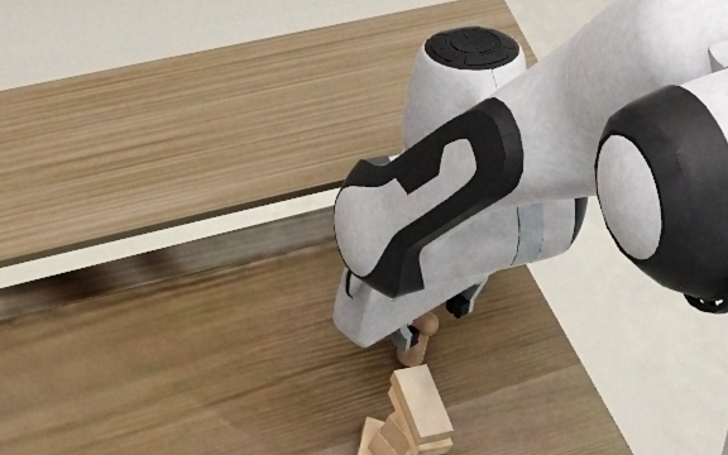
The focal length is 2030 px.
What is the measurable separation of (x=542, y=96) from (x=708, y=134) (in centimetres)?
21.9

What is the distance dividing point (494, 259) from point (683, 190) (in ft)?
1.355

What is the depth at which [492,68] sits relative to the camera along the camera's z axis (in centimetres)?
144.8

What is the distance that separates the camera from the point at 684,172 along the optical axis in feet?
3.351

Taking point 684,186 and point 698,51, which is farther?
point 698,51

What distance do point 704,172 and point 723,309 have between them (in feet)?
0.264

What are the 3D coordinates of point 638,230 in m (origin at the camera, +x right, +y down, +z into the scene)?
(0.142, 0.002, 1.047)

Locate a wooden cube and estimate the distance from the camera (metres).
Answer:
[392, 427], 1.606 metres

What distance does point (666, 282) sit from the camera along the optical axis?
1.064m

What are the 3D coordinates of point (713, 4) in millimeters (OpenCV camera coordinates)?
(193, -123, 1122)

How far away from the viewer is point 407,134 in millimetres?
1507

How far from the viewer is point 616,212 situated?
41.61 inches

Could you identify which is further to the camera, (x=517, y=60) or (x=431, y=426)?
(x=431, y=426)

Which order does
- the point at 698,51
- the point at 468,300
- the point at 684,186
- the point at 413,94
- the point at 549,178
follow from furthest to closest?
the point at 468,300, the point at 413,94, the point at 549,178, the point at 698,51, the point at 684,186

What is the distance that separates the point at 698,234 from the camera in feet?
3.371

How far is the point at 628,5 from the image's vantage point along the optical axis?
1153 millimetres

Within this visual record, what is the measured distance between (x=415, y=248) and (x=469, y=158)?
11.5 centimetres

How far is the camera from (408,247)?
1.367 metres
